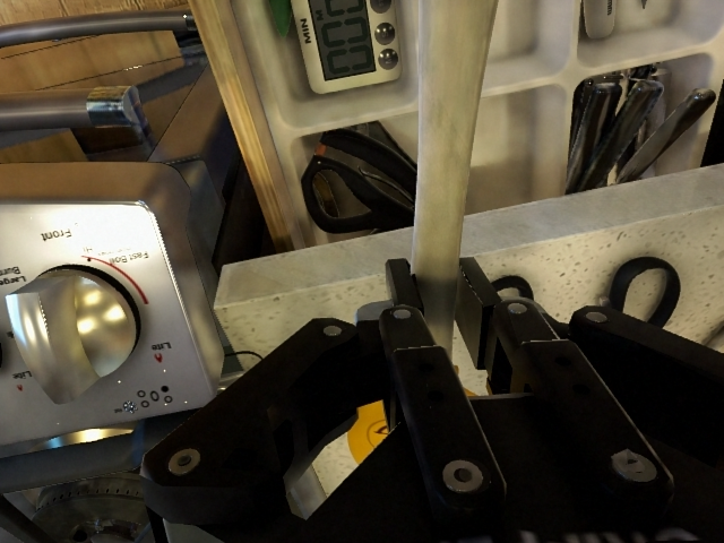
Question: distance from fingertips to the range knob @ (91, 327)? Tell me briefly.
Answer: About 0.147 metres.

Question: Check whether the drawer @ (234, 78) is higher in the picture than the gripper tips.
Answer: Yes.

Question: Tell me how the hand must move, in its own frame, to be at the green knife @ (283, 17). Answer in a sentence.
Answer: Head 0.060 metres left, 0.094 metres up and 0.189 metres forward.

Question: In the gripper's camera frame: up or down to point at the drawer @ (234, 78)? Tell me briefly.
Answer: Up, toward the drawer @ (234, 78).

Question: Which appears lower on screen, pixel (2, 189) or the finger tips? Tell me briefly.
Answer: In the picture, the finger tips appear lower than pixel (2, 189).

